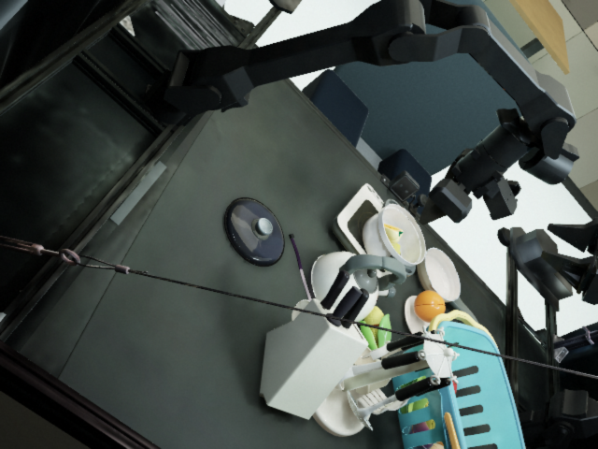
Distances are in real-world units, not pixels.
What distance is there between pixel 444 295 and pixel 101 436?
0.776 metres

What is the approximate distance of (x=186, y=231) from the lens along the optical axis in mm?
787

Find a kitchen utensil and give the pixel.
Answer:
(405, 357)

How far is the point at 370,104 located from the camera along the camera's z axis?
1.633 meters

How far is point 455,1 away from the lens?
143.3 cm

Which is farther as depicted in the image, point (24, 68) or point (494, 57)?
point (24, 68)

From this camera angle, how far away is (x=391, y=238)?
3.260 ft

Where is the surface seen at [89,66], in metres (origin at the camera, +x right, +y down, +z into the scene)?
(-0.286, -0.214, 0.772)

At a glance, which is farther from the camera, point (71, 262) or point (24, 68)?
point (24, 68)

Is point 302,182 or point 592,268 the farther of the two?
point 302,182

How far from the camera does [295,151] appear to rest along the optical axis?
1.040 m

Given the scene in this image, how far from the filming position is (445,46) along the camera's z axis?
0.676 metres

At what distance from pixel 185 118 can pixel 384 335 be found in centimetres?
45.9

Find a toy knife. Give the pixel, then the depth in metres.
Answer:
[335, 292], 0.734 metres

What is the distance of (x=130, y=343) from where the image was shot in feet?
2.167

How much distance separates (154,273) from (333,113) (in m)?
0.843

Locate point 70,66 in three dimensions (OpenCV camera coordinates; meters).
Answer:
(-0.311, -0.215, 0.773)

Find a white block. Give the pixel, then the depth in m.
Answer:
(295, 346), 0.734 m

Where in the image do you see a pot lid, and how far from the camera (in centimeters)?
[245,223], 85.4 centimeters

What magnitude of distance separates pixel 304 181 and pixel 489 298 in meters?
0.575

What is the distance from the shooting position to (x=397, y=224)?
1.055m
